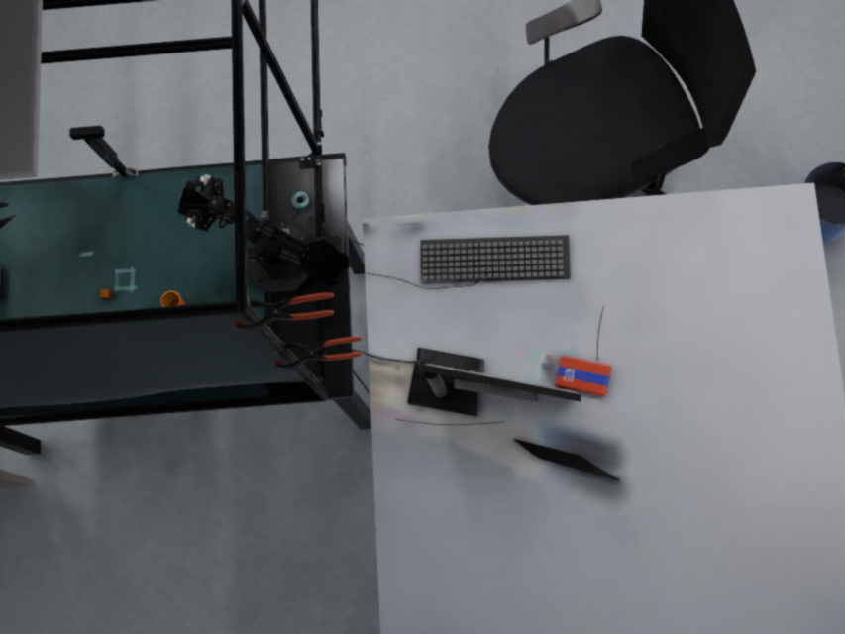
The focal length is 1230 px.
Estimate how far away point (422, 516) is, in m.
3.44
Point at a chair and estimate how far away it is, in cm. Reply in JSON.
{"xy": [645, 130], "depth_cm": 397.9}
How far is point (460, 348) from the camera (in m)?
3.56
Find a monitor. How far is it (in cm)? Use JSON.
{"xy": [464, 384], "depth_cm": 323.6}
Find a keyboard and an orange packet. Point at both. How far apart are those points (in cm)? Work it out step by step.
Keyboard: at (483, 264), depth ≈ 360.8 cm
Orange packet: at (592, 378), depth ≈ 350.3 cm
Difference across the image ≈ 45.5 cm
Depth difference = 360.8 - 350.3 = 10.5 cm
Total distance = √(difference across the image² + depth difference²) = √(45.5² + 10.5²) = 46.7 cm
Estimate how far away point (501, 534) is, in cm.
342.5
